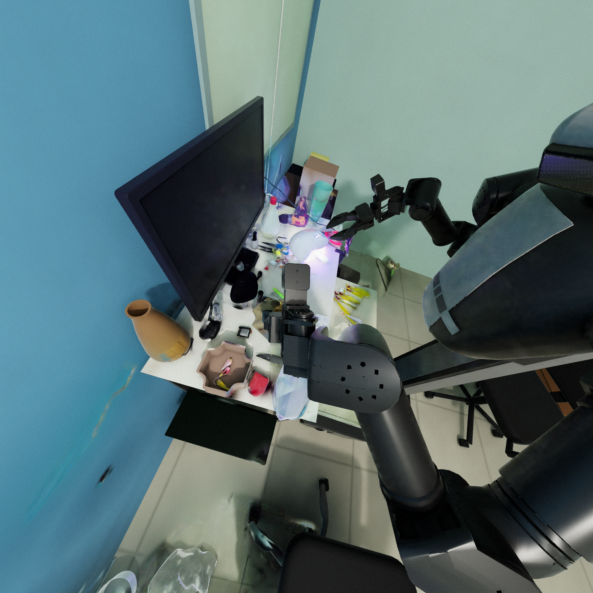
Question: What's the z-distance of the tan vase at x=158, y=345 from the camera in inches?
Answer: Approximately 18.3 in

Question: Estimate depth: the open box at x=212, y=370. In inches, please.
Answer: Approximately 22.4 in

Question: Checking: how far is the monitor at x=198, y=194 from the open box at x=212, y=370 in inches?
Answer: Approximately 18.0 in

Question: Guess how far the red case at x=256, y=380 is from the lens. In inches, please.
Answer: Approximately 22.0 in

